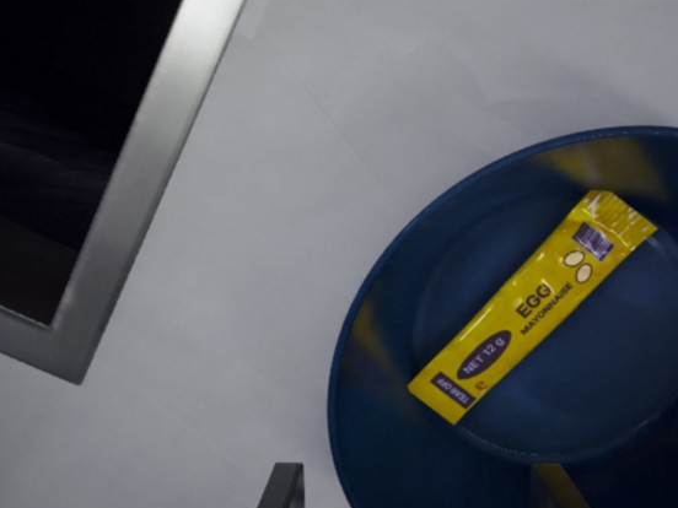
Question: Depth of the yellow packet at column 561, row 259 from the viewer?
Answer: ~25.5 cm

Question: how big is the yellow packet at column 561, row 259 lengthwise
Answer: ~10.7 cm

